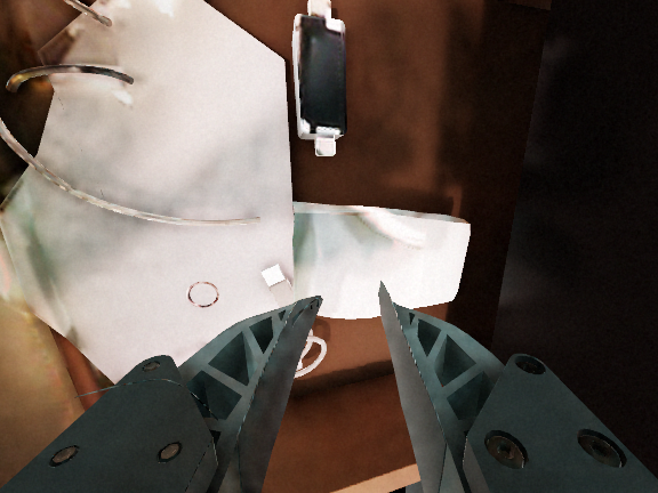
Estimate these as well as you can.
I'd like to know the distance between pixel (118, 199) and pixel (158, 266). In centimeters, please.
Estimated: 4.6 centimeters.

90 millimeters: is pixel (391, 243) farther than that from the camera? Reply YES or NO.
YES

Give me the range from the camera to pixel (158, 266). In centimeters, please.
I'd estimate 19.0 centimeters.

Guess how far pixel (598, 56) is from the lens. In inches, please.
Estimated at 3.2 inches.

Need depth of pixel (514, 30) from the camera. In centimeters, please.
It's 19.5 centimeters away.

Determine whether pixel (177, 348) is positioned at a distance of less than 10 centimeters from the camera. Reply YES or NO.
NO

